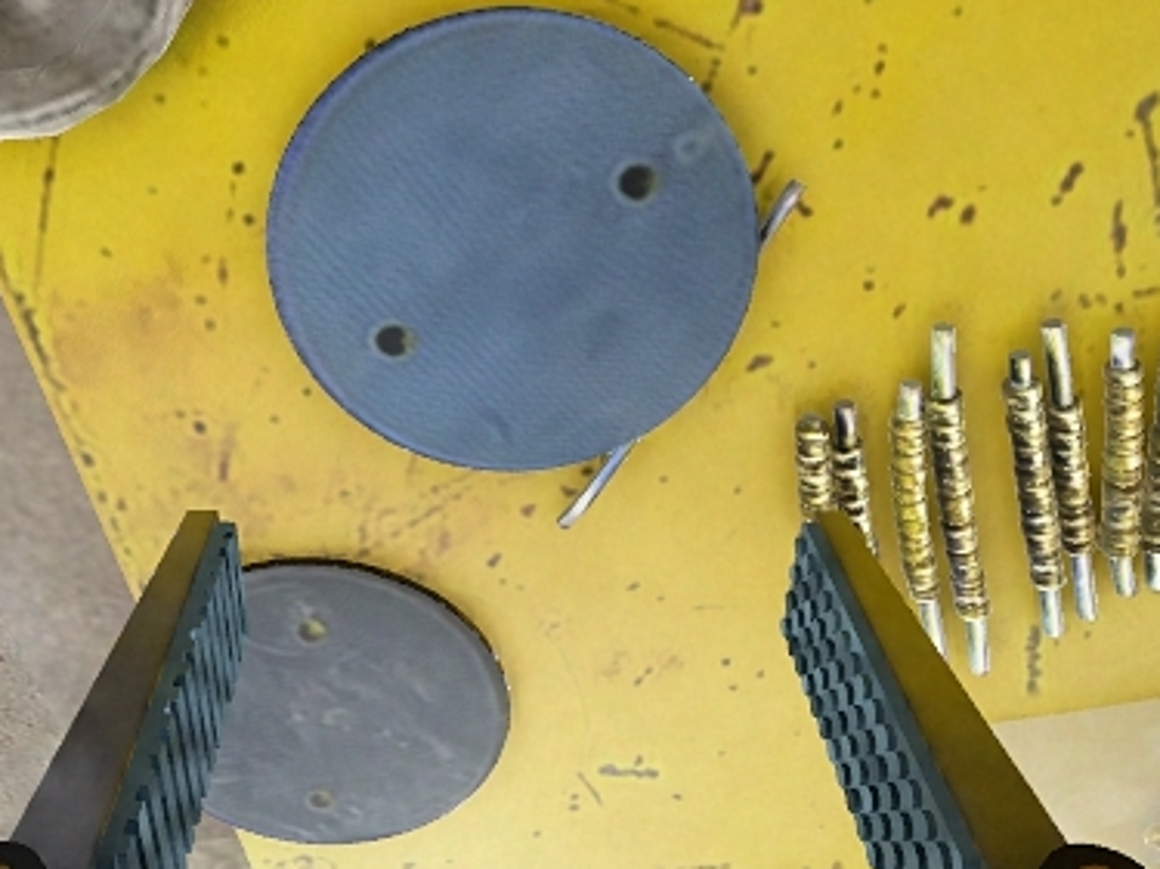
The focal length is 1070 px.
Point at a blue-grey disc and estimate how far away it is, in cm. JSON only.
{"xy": [604, 273], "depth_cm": 19.0}
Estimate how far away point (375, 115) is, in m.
0.179
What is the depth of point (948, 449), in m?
0.208
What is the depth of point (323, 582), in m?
0.226
